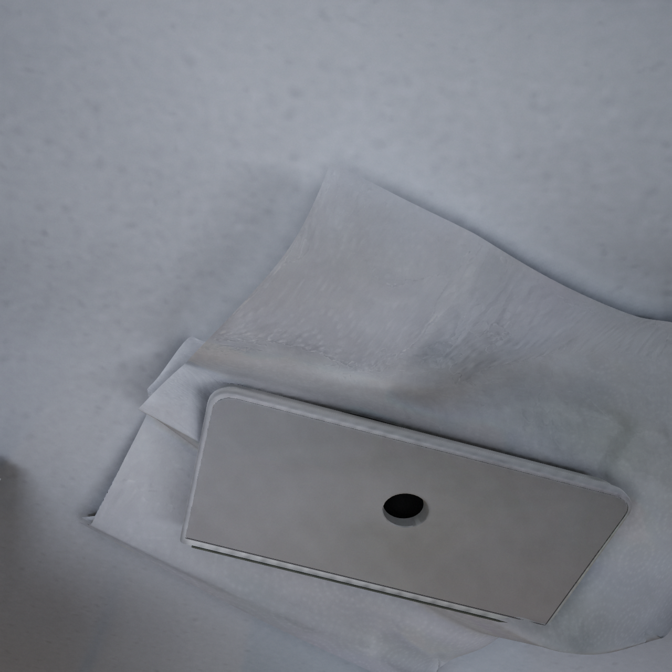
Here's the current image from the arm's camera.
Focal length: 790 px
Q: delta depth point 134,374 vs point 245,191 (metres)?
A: 0.062 m
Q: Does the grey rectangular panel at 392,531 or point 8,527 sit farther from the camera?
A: point 8,527
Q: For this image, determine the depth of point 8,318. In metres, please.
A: 0.342 m
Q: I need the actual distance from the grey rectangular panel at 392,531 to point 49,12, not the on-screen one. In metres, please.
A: 0.240 m
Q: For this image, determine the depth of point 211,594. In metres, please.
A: 0.431 m
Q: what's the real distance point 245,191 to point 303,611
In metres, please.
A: 0.240 m
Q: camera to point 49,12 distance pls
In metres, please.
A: 0.259 m
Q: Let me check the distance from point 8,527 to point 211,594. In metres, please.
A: 0.117 m
